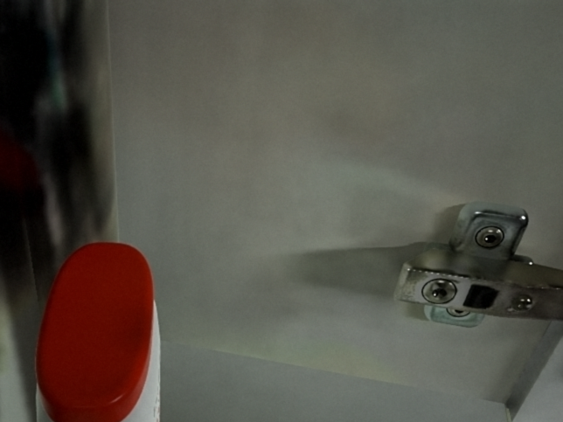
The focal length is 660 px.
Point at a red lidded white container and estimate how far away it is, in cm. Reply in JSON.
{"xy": [81, 405], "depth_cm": 11.1}
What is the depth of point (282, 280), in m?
0.251
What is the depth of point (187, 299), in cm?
26.8
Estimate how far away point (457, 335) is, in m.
0.251
